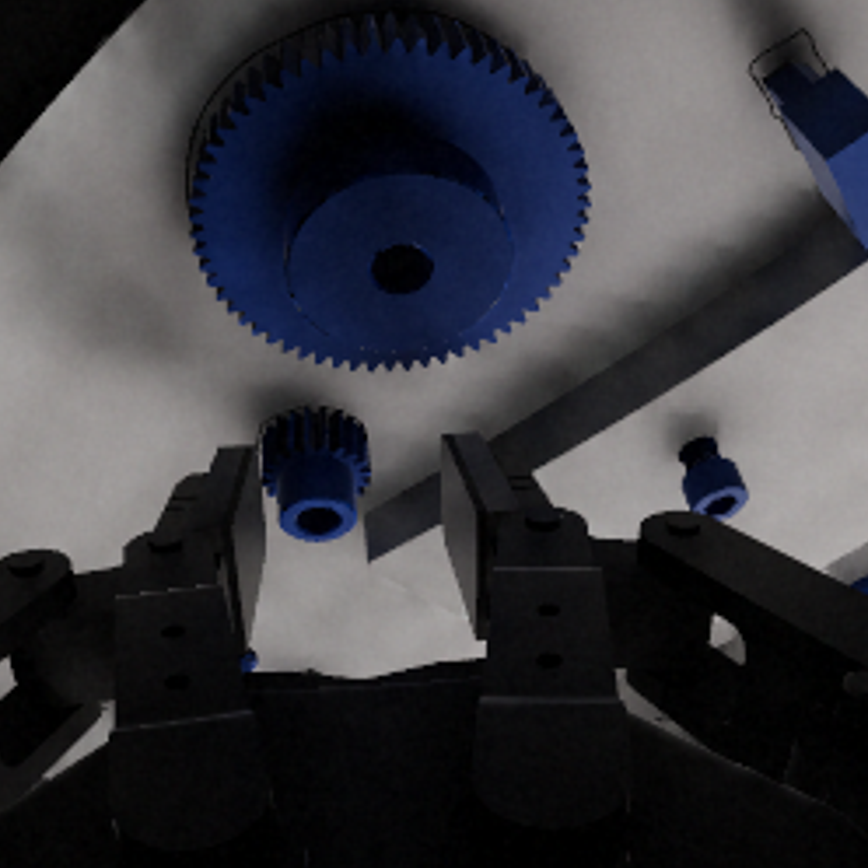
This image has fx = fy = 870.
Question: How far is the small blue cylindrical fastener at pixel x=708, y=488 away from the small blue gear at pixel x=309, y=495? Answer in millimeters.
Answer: 77

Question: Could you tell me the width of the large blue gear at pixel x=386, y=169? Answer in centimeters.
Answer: 6.0

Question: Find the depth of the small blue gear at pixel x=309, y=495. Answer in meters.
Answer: 0.160

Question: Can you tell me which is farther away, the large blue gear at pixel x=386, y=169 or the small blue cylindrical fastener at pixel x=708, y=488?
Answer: small blue cylindrical fastener

